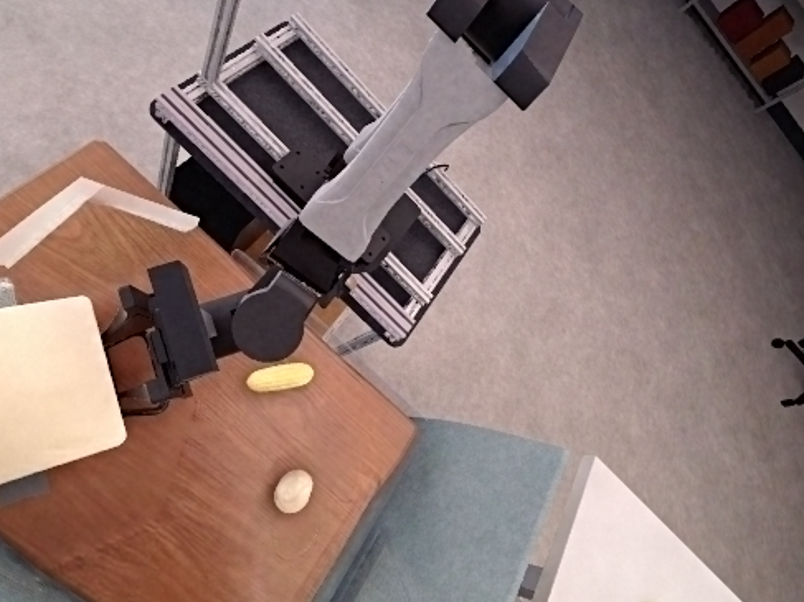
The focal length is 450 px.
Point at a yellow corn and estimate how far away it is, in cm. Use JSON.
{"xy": [281, 381], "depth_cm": 58.3}
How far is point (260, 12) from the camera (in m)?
1.617
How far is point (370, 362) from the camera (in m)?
1.460
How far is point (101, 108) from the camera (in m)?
1.276
